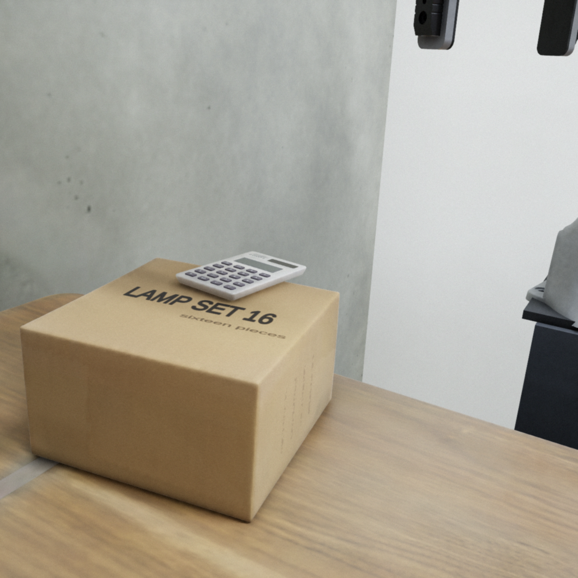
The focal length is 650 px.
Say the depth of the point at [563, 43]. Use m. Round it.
Approx. 0.38 metres.
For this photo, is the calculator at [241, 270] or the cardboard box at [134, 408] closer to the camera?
The cardboard box.
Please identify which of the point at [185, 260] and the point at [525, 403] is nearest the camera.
The point at [525, 403].
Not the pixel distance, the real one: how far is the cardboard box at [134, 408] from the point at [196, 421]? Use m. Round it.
Approx. 0.04 metres.
